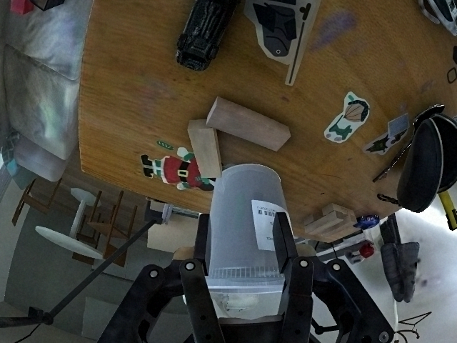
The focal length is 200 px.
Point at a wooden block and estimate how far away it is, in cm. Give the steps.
Location: (208, 155)
Opposite edges: (193, 151), (219, 146)
Span in the image = √((219 − 193)² + (151 − 146)²) = 26 px
Real span ≈ 2.6 cm
Distance = focal length × real span / span in the image = 200 × 2.6 / 26 = 20.0 cm
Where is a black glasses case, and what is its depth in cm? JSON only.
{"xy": [430, 148], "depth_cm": 13.1}
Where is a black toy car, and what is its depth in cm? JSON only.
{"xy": [210, 12], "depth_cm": 9.7}
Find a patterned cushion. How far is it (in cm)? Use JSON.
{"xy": [8, 158], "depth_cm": 87.4}
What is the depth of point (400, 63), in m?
0.118
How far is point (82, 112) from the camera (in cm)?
17.6
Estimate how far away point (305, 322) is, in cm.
6.5
